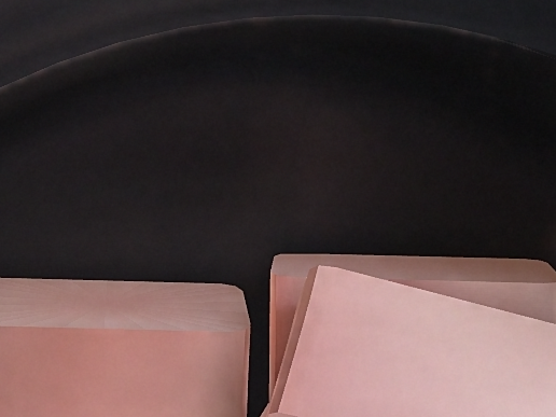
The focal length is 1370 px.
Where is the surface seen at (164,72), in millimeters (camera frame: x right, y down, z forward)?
(-15, -18, 185)

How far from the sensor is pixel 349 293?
0.17 metres

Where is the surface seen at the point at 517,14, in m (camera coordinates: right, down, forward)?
(0.024, -0.019, 0.139)

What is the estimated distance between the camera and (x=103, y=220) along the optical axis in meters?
0.20

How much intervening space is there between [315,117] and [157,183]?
0.081 ft

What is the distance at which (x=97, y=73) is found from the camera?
0.18 metres

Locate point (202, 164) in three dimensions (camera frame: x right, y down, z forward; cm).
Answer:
(-1.1, -0.6, 19.9)

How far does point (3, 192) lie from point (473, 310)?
0.07 metres

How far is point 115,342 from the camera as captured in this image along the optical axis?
0.18 metres

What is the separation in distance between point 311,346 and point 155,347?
0.083 feet

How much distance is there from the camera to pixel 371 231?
20.4cm

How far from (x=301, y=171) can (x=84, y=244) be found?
33 millimetres

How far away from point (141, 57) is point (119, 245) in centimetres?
3.6

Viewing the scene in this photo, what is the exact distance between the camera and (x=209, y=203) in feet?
0.66

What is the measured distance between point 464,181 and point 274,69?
0.111ft

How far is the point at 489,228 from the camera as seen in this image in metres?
0.20

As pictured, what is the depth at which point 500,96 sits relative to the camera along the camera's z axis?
0.18m

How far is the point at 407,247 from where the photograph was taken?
8.07 inches
